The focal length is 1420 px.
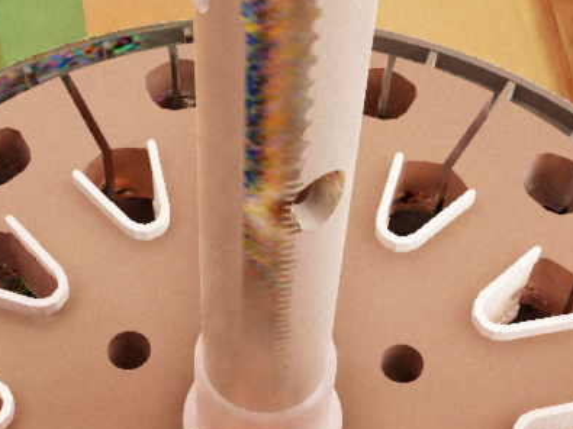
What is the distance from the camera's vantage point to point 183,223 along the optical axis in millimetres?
198

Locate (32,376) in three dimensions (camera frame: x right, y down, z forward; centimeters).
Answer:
(-3.3, 2.1, 18.5)

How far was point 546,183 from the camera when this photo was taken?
8.34 inches

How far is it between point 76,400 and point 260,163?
7.4 cm

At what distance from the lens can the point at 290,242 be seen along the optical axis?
0.427 ft

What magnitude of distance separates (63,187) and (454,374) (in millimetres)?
61

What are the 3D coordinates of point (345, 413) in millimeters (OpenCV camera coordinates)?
(8, 26, 183)

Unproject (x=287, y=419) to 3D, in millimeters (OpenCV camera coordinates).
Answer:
(0, 23, 161)

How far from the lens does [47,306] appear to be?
18.7cm

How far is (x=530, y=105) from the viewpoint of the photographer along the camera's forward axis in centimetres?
23.1

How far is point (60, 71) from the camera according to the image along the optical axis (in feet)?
0.762

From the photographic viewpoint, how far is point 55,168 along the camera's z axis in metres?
0.202

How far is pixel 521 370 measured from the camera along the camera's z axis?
18.7 centimetres

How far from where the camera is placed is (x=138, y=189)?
213mm

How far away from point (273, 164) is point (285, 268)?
0.017m
